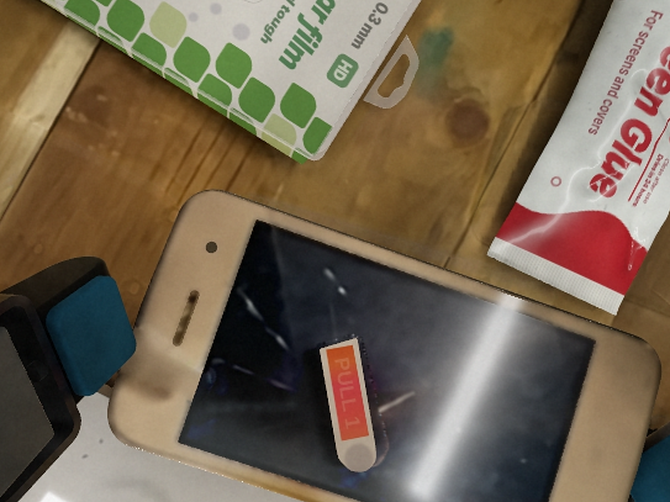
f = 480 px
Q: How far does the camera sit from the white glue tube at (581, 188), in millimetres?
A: 189
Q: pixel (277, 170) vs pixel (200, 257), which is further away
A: pixel (277, 170)
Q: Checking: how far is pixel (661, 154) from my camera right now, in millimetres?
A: 189
